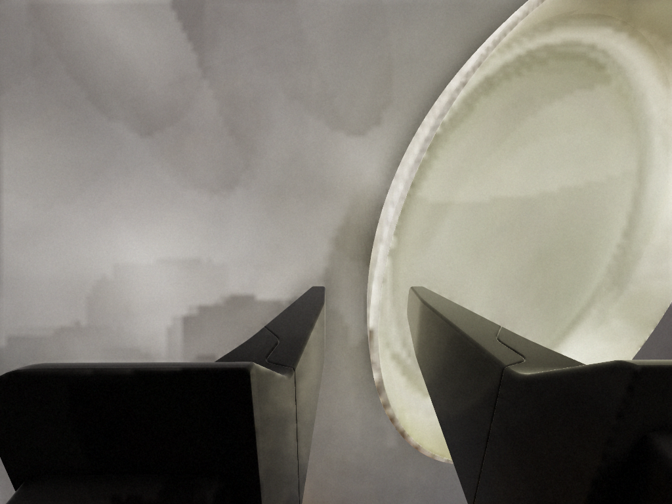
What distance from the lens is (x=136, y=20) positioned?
80 millimetres

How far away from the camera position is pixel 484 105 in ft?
0.411

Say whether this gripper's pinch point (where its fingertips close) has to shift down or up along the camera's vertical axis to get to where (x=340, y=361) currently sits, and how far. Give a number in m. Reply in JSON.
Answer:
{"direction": "down", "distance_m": 0.027}

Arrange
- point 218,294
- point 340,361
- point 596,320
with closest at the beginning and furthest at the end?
point 218,294 → point 340,361 → point 596,320

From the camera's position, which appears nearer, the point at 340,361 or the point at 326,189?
the point at 326,189

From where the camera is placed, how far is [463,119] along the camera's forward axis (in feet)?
0.405

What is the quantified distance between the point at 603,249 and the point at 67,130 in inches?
9.15

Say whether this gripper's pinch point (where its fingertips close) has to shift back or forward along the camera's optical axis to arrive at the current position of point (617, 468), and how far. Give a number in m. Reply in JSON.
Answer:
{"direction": "back", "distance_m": 0.070}

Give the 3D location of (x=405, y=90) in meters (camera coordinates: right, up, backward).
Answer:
(0.022, 0.051, -0.114)

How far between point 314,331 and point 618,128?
172mm

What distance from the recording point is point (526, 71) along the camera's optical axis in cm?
12.8

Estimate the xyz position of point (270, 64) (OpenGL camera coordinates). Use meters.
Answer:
(-0.017, 0.049, -0.095)

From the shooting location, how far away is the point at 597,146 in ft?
0.525

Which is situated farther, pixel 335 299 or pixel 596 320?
pixel 596 320

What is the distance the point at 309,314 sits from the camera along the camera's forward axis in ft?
0.281

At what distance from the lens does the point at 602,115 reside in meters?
0.154

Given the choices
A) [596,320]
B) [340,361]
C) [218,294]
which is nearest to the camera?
[218,294]

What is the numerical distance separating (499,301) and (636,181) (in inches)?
3.86

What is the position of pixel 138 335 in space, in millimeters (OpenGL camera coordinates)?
(-56, -24, -103)

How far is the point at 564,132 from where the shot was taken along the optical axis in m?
0.148

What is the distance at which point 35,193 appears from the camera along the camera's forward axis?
0.082m

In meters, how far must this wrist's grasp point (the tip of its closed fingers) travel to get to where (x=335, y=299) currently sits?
0.019

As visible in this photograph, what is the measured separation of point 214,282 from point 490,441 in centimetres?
8.1

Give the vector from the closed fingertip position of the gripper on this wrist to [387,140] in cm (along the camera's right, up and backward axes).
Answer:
(0.7, 5.2, -0.4)

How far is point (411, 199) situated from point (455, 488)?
0.189m

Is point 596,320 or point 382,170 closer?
point 382,170

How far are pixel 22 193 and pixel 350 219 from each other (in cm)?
8.5
